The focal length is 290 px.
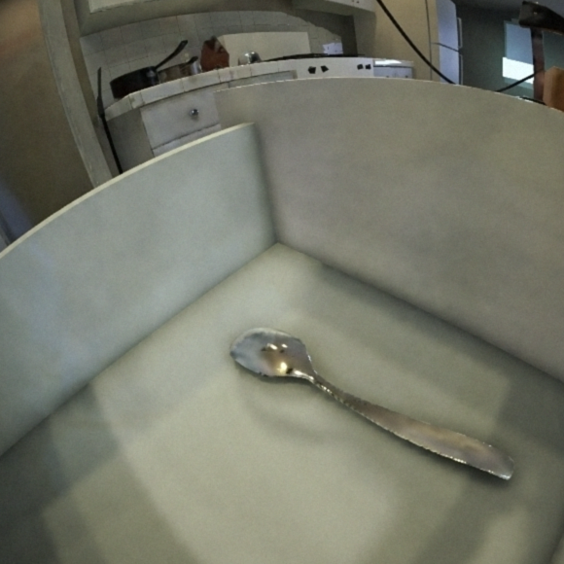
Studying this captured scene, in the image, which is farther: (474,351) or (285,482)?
(474,351)

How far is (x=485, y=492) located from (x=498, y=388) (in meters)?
0.05

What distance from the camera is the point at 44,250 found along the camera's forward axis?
0.352 ft

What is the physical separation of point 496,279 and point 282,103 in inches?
5.81

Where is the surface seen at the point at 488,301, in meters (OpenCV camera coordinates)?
(0.105, 0.010, 0.120)

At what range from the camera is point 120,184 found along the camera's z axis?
125 mm

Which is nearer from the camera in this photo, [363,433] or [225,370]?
[363,433]

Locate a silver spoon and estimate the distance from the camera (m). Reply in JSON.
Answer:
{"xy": [267, 359], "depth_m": 0.134}

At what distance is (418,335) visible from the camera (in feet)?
0.48

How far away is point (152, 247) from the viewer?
0.15m

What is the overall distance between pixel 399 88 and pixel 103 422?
22.4cm

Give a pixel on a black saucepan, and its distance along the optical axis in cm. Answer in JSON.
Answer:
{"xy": [120, 85], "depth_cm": 70.6}

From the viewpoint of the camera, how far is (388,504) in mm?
86

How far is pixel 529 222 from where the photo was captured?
0.09 metres

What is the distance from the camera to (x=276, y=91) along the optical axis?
14.0 cm

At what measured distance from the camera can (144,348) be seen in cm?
16.7

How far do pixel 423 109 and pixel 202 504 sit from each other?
0.19m

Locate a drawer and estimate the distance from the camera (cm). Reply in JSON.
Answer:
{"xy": [161, 126], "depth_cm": 82.6}

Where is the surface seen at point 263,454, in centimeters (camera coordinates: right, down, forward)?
(-0.8, 7.7, 11.2)

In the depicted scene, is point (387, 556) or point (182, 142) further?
point (182, 142)
